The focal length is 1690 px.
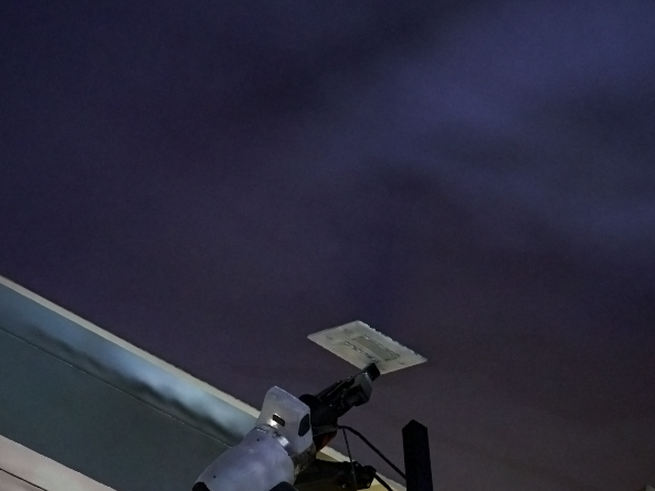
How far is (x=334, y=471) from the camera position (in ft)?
7.516

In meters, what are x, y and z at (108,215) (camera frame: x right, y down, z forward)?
(-0.293, -0.040, 2.262)

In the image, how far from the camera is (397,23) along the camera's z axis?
5.412ft

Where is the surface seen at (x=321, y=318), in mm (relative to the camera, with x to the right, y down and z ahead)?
(-8, 102, 2359)

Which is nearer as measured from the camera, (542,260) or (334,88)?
(334,88)

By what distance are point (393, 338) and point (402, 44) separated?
0.743 metres

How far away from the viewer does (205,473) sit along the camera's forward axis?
221.9cm

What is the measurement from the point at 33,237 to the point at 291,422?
473 mm

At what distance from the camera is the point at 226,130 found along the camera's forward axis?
1.949m

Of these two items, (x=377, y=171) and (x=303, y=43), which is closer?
(x=303, y=43)

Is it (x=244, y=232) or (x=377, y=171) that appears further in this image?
(x=244, y=232)

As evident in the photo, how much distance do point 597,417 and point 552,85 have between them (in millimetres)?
838

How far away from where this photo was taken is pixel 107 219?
89.48 inches

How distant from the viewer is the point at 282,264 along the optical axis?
7.335ft

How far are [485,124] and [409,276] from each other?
0.424 m

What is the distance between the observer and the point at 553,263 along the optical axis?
200.2 centimetres

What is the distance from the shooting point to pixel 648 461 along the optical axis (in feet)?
8.117

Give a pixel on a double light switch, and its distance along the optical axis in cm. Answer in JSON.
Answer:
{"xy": [350, 330], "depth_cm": 235.6}
